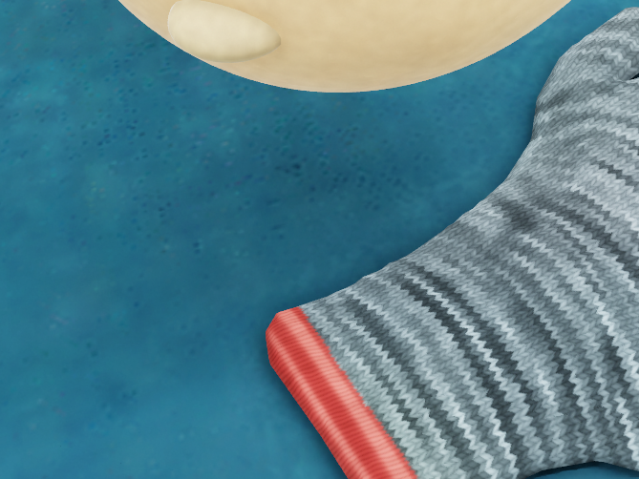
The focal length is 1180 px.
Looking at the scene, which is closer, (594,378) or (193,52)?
(193,52)

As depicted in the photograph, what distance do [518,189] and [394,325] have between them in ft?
0.172

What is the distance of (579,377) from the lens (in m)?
0.257

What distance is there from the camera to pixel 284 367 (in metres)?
0.272

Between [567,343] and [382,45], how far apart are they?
118 mm

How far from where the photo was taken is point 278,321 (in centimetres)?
27.9

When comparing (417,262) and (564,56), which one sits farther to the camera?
(564,56)

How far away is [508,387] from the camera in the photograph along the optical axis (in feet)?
0.840

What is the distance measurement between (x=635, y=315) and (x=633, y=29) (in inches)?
3.92

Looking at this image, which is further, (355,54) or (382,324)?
(382,324)

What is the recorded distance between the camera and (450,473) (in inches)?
9.76

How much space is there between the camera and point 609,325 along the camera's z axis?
26.3 cm

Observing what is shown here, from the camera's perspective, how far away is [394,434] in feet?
0.830

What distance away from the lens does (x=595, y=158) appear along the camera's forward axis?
0.964 feet

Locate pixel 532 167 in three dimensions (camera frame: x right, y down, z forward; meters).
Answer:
(0.054, -0.018, 0.300)

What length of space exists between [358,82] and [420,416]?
0.100 metres

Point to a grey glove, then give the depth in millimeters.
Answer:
(484, 352), 261 millimeters

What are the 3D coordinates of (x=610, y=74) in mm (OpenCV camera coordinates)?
(78, -44, 317)
